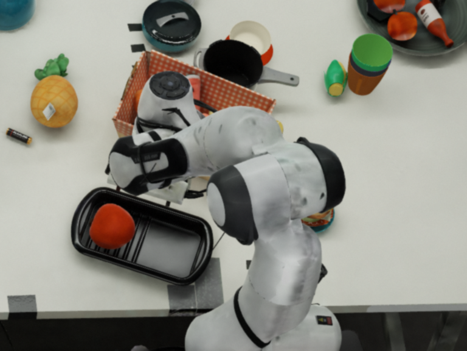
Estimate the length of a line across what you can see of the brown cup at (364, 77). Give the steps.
True size ≈ 6.4 cm
Endpoints: (347, 70), (378, 83)
Size in pixels = √((378 - 347)² + (83 - 70)²) = 34 px
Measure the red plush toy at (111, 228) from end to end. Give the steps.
True size ≈ 8.1 cm
Endpoints: (98, 246), (125, 210)
Size in pixels = √((125 - 98)² + (246 - 210)²) = 45 px
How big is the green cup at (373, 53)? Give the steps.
True size ≈ 7.8 cm
Endpoints: (353, 43), (389, 61)
Size in pixels = √((389 - 353)² + (61 - 43)²) = 40 px
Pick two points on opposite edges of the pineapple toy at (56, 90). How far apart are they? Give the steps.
True size ≈ 8.1 cm
Endpoints: (31, 97), (73, 87)
Size in pixels = √((73 - 31)² + (97 - 87)²) = 43 px
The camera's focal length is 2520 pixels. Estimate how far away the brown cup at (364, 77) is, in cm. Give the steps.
Distance from the camera = focal length · true size / size in pixels = 2520 · 6.4 / 34 = 474.4 cm
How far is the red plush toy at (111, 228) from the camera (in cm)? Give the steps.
Distance from the camera = focal length · true size / size in pixels = 2520 · 8.1 / 45 = 453.6 cm
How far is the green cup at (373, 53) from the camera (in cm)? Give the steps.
Distance from the camera = focal length · true size / size in pixels = 2520 · 7.8 / 40 = 491.4 cm
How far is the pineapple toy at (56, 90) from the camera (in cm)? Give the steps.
Distance from the camera = focal length · true size / size in pixels = 2520 · 8.1 / 43 = 474.7 cm
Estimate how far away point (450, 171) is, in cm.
476.8
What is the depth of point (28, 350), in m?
5.313
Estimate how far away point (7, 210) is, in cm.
458.6
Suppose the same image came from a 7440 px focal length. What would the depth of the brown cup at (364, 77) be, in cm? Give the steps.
Distance from the camera = focal length · true size / size in pixels = 7440 · 6.4 / 34 = 1400.5 cm
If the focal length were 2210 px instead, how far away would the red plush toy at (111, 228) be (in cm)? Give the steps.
Distance from the camera = focal length · true size / size in pixels = 2210 · 8.1 / 45 = 397.8 cm
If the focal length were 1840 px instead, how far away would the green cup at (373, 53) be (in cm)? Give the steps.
Distance from the camera = focal length · true size / size in pixels = 1840 · 7.8 / 40 = 358.8 cm
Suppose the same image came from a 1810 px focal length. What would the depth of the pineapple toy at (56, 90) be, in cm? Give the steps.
Distance from the camera = focal length · true size / size in pixels = 1810 · 8.1 / 43 = 341.0 cm
